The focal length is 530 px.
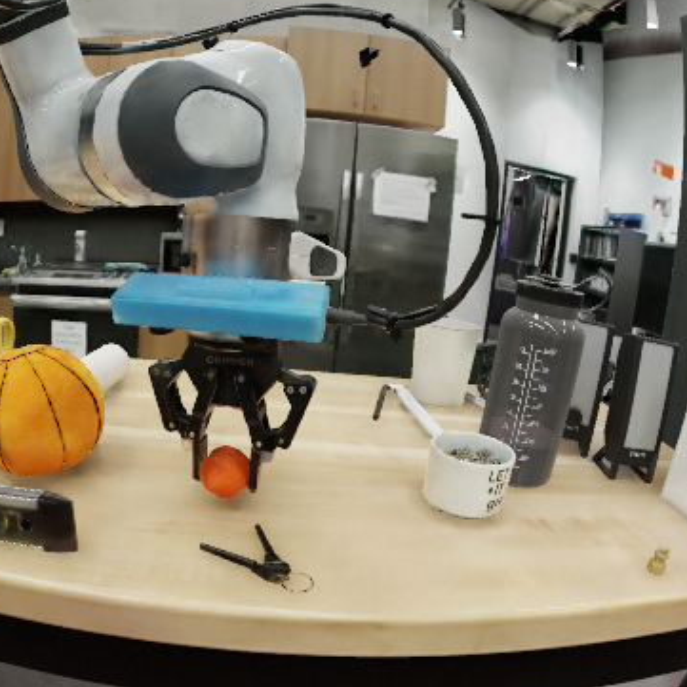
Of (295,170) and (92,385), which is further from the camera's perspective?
(92,385)

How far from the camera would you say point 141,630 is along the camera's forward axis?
29.3 centimetres

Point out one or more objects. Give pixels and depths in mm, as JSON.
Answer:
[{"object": "dark water bottle", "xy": [516, 402], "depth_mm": 506}]

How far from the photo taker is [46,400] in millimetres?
397

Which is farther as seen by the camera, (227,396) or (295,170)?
(227,396)

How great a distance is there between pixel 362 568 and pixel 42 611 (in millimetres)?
230

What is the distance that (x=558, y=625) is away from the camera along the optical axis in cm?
32.5

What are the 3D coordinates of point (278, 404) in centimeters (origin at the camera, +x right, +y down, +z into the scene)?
(-8.6, 8.1, 69.6)

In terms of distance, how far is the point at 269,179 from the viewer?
0.356 metres

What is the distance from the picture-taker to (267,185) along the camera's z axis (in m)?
0.356

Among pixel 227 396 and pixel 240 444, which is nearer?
pixel 227 396

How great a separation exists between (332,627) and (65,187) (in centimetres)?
34.4

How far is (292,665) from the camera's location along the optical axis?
0.332 metres

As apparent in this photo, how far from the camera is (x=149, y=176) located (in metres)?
0.275

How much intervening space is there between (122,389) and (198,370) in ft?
1.100

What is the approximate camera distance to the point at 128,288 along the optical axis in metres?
0.318

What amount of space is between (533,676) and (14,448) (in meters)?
0.479

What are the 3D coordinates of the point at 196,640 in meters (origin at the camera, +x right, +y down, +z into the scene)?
(-0.092, 0.193, 0.298)
